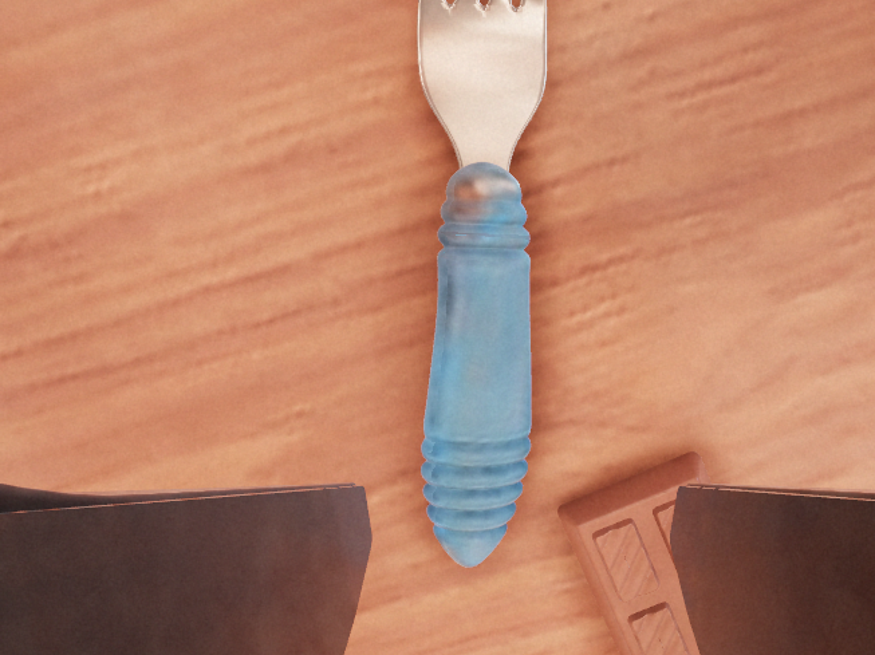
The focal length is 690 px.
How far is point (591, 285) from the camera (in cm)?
15.0
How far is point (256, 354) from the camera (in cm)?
15.2
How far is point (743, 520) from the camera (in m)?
0.07
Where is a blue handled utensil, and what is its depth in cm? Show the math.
Position in the image: (472, 492)
Edge pixels: (477, 565), (482, 5)
Size in the image = sqrt((482 - 477)**2 + (565 - 5)**2) = 560 px
Actual size ~ 11.6 cm
Distance = focal length * actual size / size in the image = 690 * 11.6 / 560 = 14.3 cm
